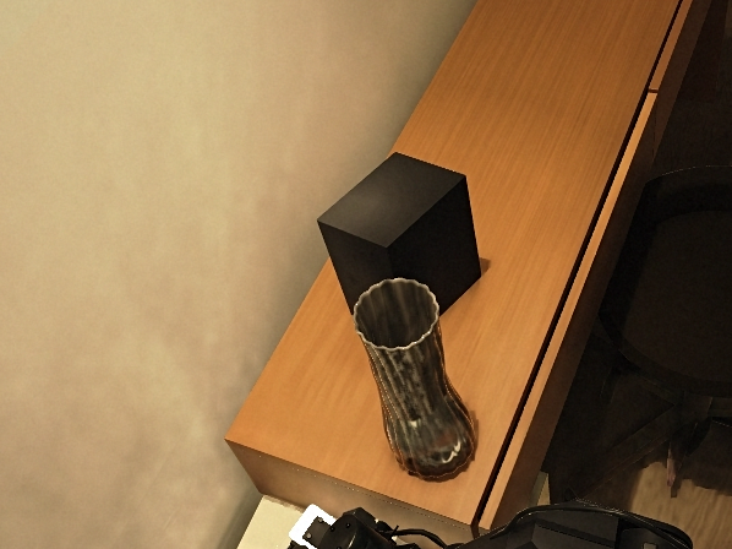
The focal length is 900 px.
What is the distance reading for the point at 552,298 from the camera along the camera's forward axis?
112.1 centimetres

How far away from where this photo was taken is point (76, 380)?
0.85 m

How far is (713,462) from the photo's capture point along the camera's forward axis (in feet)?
5.56

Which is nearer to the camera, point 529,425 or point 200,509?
point 529,425

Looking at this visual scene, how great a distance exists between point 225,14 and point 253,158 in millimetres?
178

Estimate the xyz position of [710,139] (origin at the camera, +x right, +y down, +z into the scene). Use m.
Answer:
(0.842, -0.330, 2.201)

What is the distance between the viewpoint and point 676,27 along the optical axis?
137.9 centimetres

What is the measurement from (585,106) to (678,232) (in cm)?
28.9

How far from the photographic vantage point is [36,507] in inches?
33.08

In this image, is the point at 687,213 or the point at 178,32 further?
the point at 687,213

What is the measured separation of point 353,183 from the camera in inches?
52.16

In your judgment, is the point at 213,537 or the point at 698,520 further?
the point at 698,520

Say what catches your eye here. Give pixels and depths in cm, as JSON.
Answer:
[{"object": "smoky ribbed vase", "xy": [438, 438], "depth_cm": 95.1}]

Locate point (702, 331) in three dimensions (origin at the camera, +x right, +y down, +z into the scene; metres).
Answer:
(0.497, 0.084, 1.333)

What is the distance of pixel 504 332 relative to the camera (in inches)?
43.44

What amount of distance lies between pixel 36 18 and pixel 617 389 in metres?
1.42

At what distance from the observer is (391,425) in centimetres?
97.4

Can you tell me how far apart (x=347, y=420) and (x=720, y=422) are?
933 millimetres
